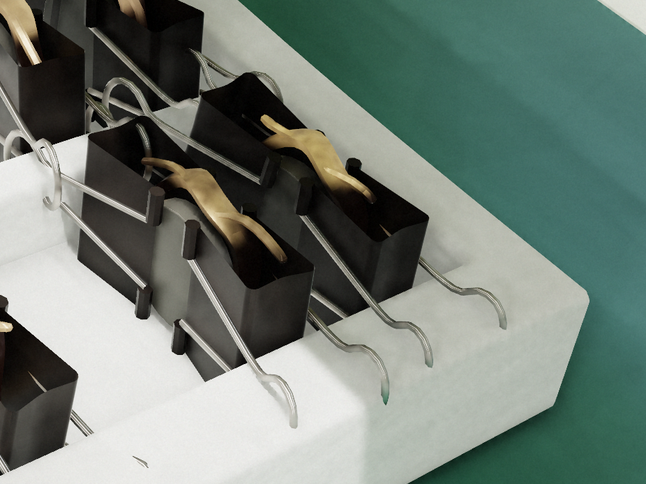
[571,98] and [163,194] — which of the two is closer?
[163,194]

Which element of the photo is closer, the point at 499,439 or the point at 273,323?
the point at 273,323

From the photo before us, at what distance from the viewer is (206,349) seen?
0.495 metres

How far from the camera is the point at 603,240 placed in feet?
2.024

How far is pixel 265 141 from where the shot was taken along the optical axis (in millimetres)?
526

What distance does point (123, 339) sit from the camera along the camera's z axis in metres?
0.512

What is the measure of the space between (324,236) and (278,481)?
79 millimetres

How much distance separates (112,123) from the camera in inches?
20.94

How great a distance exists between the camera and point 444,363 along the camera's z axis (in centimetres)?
49.0

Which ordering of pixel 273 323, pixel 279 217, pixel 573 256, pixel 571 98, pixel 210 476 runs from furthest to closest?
pixel 571 98 > pixel 573 256 > pixel 279 217 > pixel 273 323 > pixel 210 476

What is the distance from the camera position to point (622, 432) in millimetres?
548

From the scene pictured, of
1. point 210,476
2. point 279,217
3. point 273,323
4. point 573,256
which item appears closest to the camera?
point 210,476

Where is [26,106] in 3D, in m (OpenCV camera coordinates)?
(-0.083, -0.038, 0.528)

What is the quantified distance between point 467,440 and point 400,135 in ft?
0.496

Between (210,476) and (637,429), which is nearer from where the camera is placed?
(210,476)

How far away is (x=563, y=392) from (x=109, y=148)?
0.498 feet

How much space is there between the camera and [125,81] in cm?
54.0

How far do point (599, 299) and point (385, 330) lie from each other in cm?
12.1

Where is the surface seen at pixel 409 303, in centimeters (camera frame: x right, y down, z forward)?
(2.3, 1.6, 50.5)

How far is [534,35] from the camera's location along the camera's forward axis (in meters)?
0.707

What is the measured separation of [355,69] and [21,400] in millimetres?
244

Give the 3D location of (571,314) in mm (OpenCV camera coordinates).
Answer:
(68, 20, 519)

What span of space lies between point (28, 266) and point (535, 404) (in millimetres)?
148
